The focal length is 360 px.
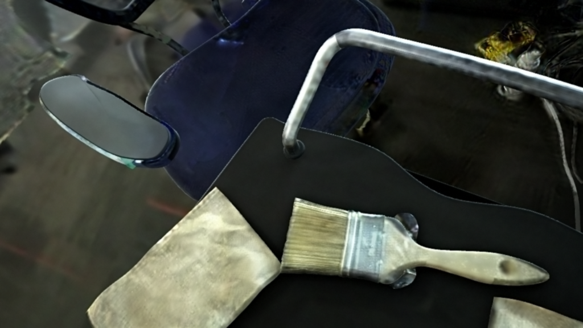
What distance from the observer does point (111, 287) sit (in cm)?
34.2

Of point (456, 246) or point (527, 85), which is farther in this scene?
point (456, 246)

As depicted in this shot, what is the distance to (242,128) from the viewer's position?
2.025 feet

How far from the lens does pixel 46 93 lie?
553 mm

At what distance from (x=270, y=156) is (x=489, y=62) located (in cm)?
20.8

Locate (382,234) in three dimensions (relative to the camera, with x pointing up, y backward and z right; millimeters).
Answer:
(-61, -309, 78)

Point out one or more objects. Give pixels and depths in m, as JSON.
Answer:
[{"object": "paint brush", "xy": [358, 253], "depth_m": 0.305}]

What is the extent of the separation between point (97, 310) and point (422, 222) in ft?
1.009

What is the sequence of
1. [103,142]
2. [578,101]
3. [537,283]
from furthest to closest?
[103,142] → [537,283] → [578,101]

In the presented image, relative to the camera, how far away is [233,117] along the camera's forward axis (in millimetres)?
634

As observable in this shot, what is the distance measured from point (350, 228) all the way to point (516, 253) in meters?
0.136

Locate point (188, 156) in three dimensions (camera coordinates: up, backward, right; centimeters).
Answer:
(1.2, -61.3, -17.4)

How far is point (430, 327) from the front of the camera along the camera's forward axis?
0.290 meters

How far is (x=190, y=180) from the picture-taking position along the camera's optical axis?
59.7 cm

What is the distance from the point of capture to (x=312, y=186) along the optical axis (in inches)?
13.80

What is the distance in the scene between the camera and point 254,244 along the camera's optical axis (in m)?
0.333

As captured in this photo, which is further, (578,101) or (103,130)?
(103,130)

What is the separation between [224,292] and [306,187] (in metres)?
0.122
